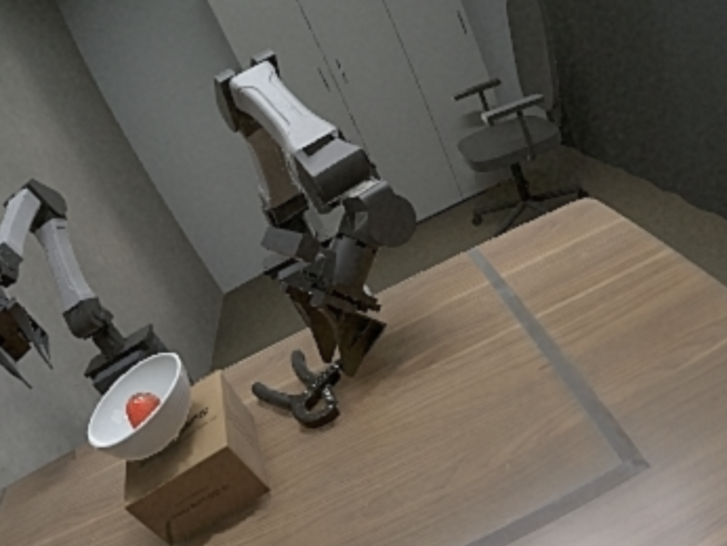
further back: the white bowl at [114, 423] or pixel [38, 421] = pixel [38, 421]
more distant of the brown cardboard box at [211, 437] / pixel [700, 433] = brown cardboard box at [211, 437]
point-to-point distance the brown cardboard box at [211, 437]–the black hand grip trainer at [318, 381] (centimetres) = 16.3
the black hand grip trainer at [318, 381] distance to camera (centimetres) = 62.9
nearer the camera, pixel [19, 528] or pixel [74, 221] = pixel [19, 528]
